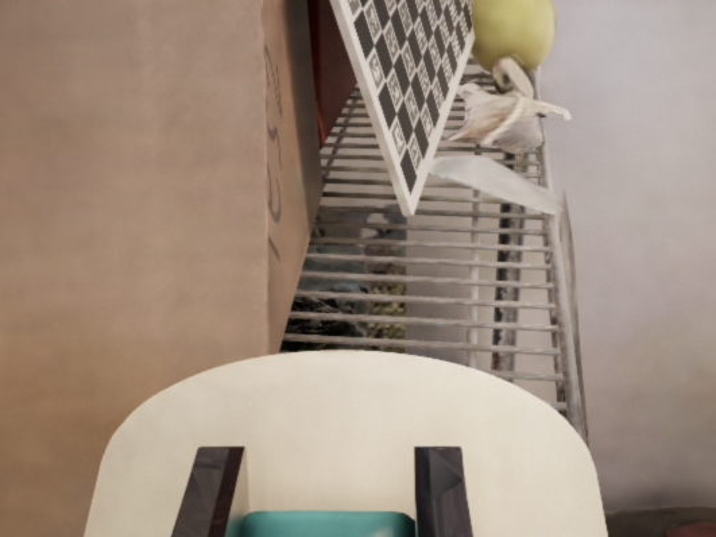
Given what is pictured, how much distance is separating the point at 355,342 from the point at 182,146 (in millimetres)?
178

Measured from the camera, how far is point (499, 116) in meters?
0.634

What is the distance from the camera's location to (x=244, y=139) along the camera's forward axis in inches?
11.23

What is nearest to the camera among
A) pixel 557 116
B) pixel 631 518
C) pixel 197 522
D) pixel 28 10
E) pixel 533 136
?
pixel 197 522

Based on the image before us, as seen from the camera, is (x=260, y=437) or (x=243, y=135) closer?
(x=260, y=437)

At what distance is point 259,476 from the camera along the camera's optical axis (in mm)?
164

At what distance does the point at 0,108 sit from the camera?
0.945ft

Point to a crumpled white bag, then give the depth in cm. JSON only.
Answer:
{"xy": [506, 119], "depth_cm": 62.5}

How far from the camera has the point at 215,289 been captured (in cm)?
29.4

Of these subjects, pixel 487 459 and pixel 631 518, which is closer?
pixel 487 459

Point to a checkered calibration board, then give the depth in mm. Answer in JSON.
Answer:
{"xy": [425, 74], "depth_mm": 560}

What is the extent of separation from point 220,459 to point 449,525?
3.7 centimetres

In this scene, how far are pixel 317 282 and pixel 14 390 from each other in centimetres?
49.3

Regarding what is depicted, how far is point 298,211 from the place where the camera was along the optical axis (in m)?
0.487

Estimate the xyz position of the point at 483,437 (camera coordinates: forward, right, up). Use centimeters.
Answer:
(17.4, 2.4, -3.3)

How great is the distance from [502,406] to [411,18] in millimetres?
409

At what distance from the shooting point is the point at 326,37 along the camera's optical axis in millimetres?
619

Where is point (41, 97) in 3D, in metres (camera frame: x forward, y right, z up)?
(0.287, -0.101, 0.054)

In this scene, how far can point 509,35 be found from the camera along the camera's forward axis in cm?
69.1
